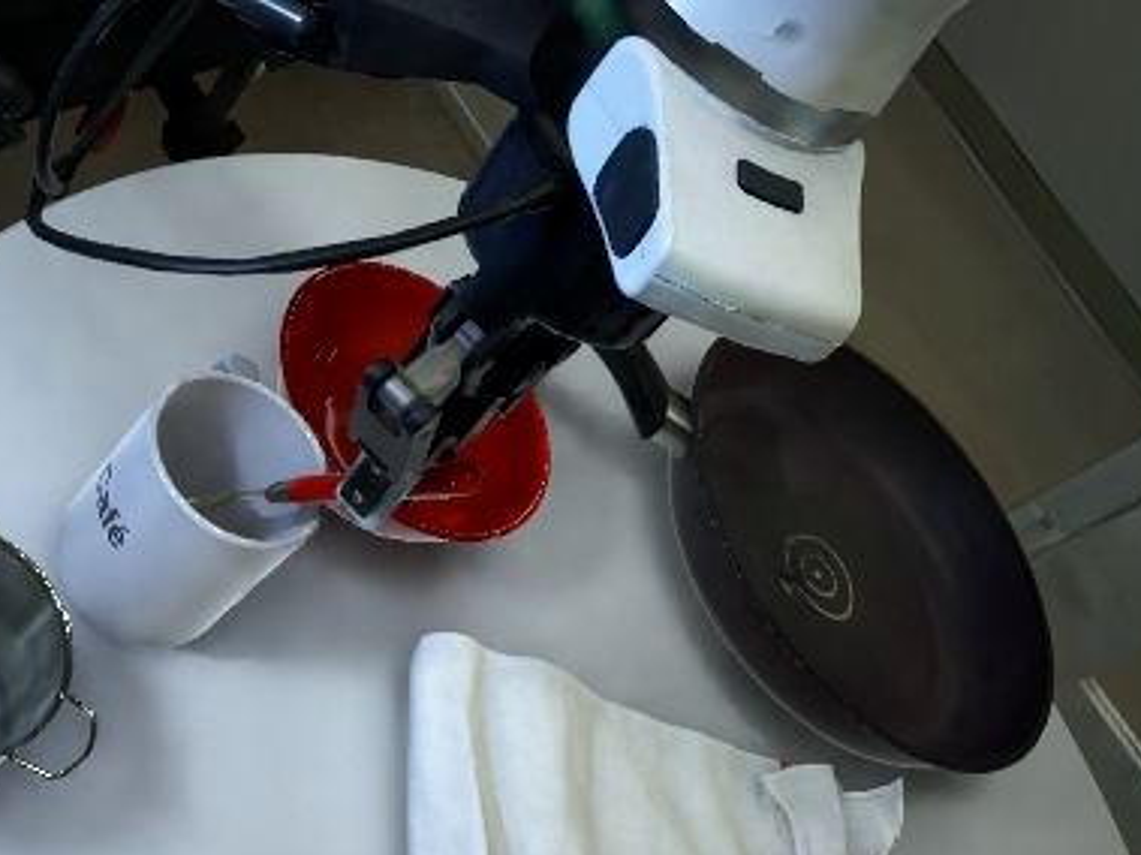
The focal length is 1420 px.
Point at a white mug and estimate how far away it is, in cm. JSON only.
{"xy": [146, 594], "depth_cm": 57.9}
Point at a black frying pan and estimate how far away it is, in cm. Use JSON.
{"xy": [877, 564], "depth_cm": 96.1}
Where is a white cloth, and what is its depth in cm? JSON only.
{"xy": [519, 784], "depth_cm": 65.4}
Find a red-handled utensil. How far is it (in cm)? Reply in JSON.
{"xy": [311, 489], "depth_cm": 54.6}
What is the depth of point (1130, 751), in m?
1.853
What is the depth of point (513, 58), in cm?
40.2
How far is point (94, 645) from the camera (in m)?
0.602
